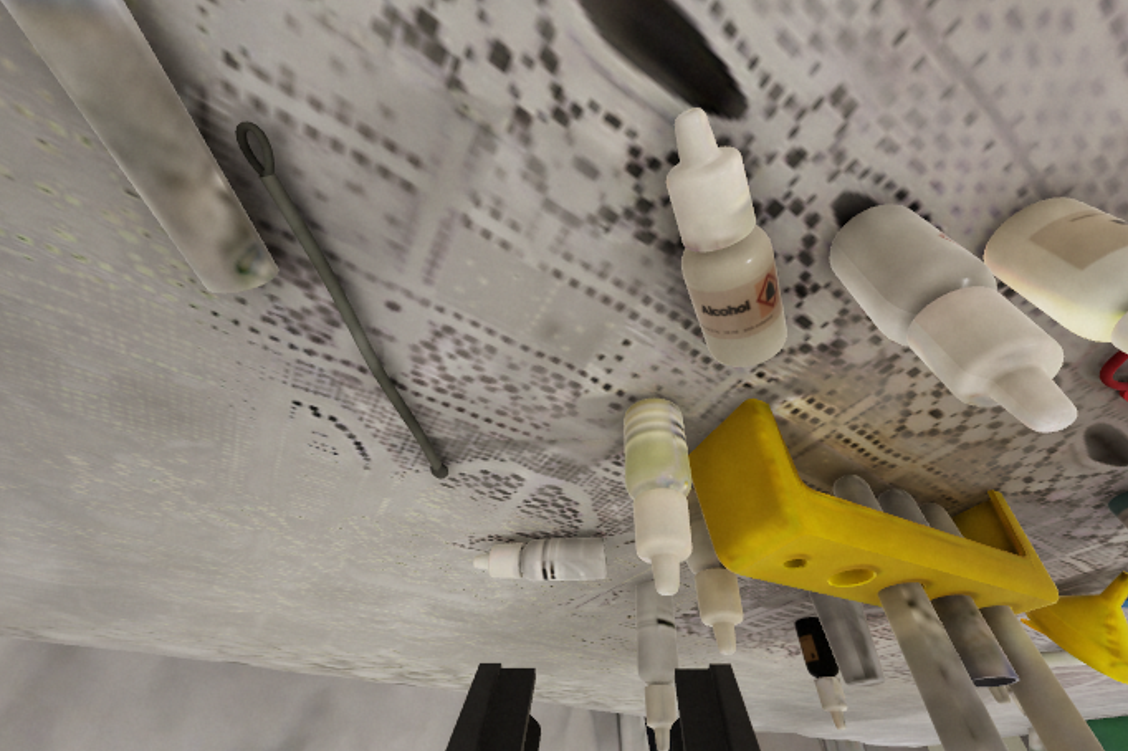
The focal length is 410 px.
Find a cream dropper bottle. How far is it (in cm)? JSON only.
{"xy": [1082, 285], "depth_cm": 9.3}
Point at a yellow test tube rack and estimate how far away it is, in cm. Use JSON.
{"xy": [807, 540], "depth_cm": 13.3}
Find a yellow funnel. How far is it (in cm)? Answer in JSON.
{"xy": [1089, 636], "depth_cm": 25.9}
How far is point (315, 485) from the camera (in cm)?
20.6
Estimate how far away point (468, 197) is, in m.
0.111
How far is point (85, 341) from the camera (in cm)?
14.4
